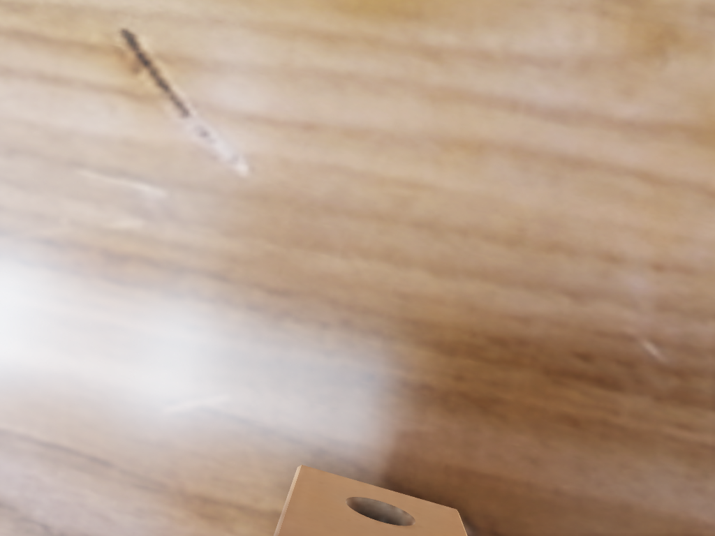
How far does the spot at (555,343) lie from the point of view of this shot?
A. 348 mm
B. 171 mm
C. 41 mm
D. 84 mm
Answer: B
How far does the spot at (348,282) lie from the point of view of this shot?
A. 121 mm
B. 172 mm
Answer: B
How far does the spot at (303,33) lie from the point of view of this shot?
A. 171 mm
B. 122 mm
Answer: A
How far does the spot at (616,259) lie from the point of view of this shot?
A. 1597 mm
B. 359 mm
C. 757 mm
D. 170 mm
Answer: D
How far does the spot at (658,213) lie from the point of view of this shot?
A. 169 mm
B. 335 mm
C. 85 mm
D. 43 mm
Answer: A
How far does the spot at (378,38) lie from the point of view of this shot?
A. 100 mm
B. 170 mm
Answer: B
